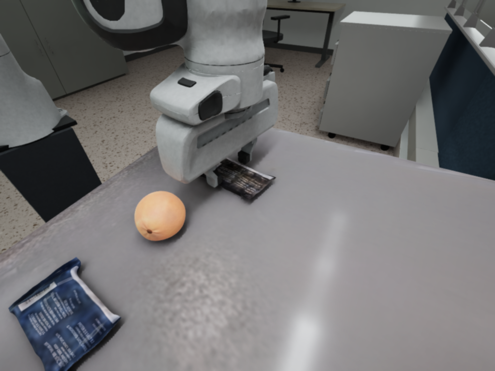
The real-world width of the orange is close to 5.6cm.
The distance between the camera and the orange comes out to 26.6cm.
